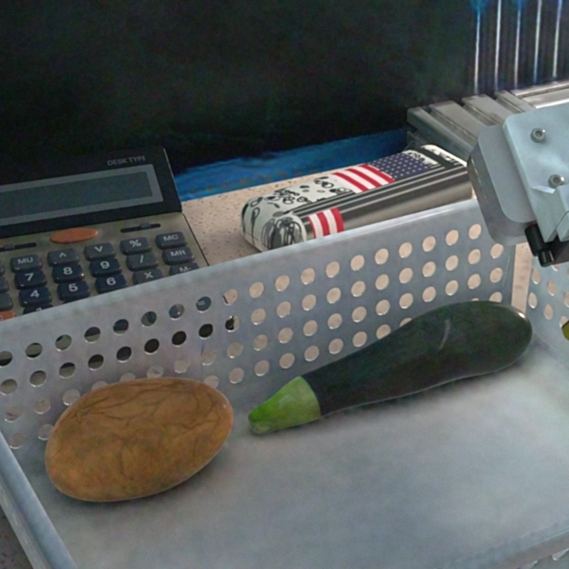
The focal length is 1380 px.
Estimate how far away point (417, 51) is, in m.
1.064
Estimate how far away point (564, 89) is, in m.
1.133
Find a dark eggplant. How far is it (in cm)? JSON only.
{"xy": [391, 361], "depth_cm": 70.9}
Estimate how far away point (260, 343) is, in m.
0.785
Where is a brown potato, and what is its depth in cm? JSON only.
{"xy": [132, 424], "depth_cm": 63.9}
